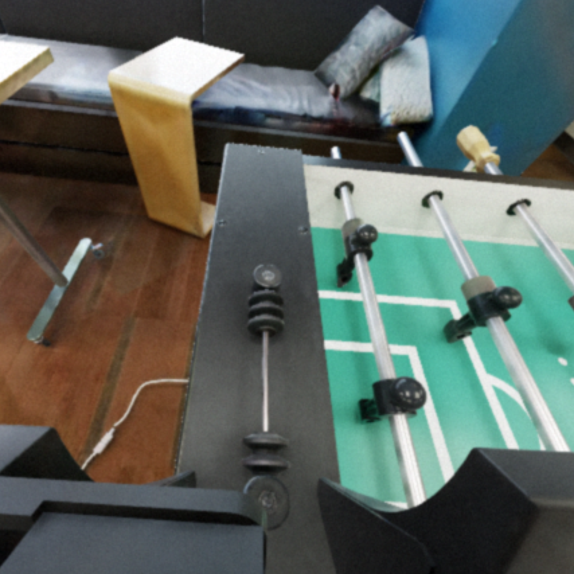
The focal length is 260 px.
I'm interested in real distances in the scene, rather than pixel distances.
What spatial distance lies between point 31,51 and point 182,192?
0.632 meters

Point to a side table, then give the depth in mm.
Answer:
(171, 188), 1306 mm

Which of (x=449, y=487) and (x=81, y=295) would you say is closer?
(x=449, y=487)

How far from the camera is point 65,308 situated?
3.410 ft

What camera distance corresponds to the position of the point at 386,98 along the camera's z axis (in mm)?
1533

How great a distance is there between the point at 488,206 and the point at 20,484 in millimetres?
639

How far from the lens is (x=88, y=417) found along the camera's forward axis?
31.09 inches

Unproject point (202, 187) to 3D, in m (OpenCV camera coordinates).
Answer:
(-0.586, -0.594, 1.714)

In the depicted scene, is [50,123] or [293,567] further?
[50,123]

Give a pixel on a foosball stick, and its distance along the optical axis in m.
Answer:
(491,301), 0.354 m

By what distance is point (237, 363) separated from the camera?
208 millimetres

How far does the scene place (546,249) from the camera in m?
0.474

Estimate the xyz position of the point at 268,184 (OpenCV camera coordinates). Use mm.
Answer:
(-37, -128, 378)

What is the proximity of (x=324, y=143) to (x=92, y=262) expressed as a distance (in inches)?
54.12

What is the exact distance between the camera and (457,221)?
0.554 meters

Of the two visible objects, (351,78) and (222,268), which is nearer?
(222,268)

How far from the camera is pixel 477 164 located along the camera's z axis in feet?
2.044

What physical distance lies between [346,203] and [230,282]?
0.259 m

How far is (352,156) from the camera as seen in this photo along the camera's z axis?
5.440ft
